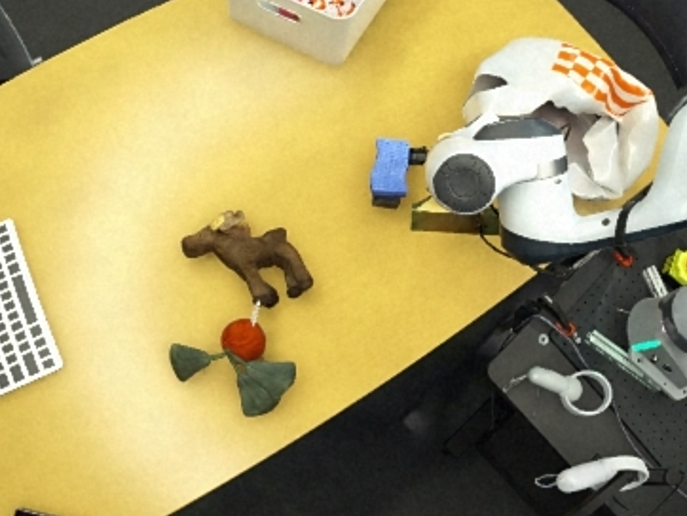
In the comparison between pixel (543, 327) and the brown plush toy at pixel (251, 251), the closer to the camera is the brown plush toy at pixel (251, 251).
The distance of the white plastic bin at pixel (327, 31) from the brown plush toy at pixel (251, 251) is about 44.8 cm.
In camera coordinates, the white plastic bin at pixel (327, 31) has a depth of 107.3 cm.
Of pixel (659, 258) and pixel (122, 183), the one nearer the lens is pixel (122, 183).
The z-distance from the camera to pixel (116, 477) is 88.8 cm.
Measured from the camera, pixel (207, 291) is 100.6 cm away.
